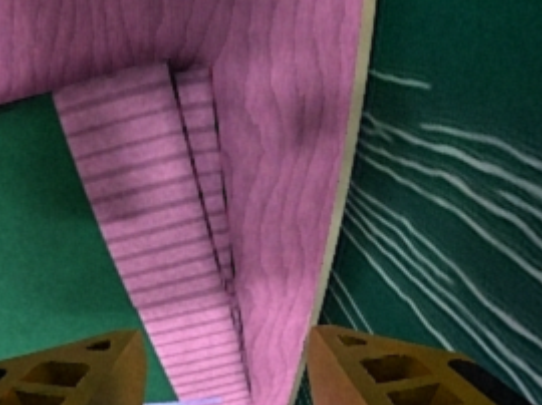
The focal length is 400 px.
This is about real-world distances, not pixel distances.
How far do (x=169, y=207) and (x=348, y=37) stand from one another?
7.4cm

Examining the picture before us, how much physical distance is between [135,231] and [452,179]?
0.117m

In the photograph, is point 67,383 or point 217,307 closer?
point 67,383

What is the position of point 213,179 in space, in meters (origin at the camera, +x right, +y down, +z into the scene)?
(-0.017, -0.007, 0.117)

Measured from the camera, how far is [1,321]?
11.4 cm

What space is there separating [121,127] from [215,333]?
84 mm

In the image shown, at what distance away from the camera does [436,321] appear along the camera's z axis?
0.155 meters

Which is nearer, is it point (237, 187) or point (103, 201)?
point (103, 201)

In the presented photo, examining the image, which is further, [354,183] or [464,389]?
[354,183]

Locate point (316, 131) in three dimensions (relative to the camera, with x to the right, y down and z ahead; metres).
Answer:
(0.014, -0.022, 0.124)

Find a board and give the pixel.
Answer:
[47,33]

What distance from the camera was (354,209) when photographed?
0.747ft

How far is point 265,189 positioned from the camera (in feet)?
0.422

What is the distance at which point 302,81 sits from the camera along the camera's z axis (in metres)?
0.115

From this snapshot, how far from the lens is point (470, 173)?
0.135m

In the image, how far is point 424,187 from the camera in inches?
6.42

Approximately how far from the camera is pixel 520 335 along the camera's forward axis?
10.9 cm

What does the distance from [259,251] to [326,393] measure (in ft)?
0.224
